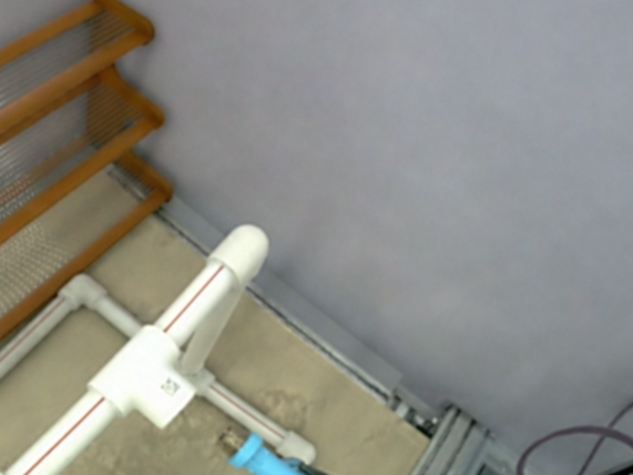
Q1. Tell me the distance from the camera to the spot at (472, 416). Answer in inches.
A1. 34.9

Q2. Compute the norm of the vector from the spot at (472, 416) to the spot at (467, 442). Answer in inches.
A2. 1.6

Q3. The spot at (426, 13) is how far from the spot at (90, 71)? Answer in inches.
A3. 15.6

